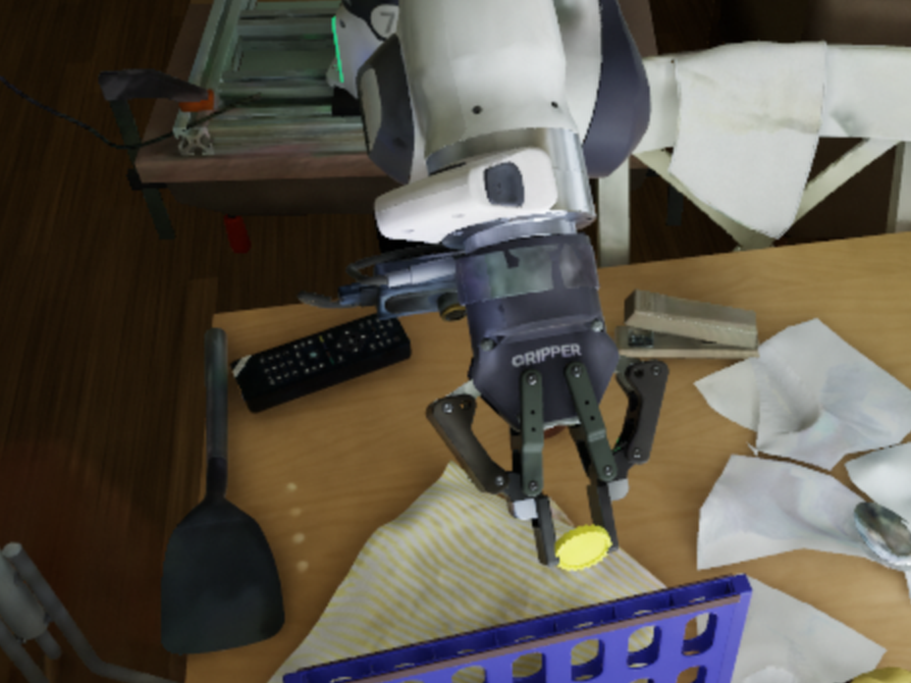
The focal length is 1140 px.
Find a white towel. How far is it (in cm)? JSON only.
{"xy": [776, 118], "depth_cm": 117.6}
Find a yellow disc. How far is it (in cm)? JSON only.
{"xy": [584, 548], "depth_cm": 62.2}
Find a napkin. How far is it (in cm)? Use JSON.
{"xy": [847, 420], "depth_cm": 102.1}
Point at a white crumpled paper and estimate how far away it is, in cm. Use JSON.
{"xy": [770, 501], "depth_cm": 96.2}
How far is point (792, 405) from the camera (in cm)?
106.1
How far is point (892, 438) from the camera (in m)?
1.010
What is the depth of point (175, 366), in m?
2.098
